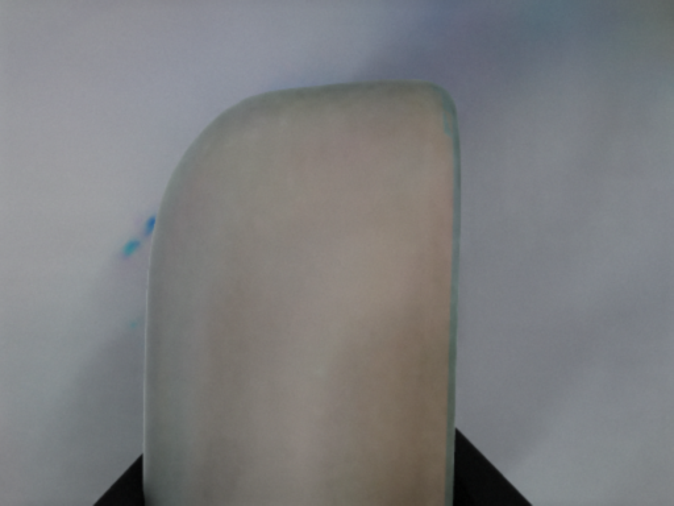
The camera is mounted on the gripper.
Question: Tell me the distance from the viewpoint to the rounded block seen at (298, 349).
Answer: Close to 0.082 metres.

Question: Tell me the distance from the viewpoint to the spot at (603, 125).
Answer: Close to 0.163 metres.

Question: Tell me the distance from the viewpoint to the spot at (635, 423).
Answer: Close to 0.170 metres.

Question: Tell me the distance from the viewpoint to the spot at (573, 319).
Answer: Close to 0.167 metres.

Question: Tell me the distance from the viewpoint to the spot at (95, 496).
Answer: Close to 0.169 metres.

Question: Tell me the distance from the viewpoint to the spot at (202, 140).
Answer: Close to 0.089 metres.

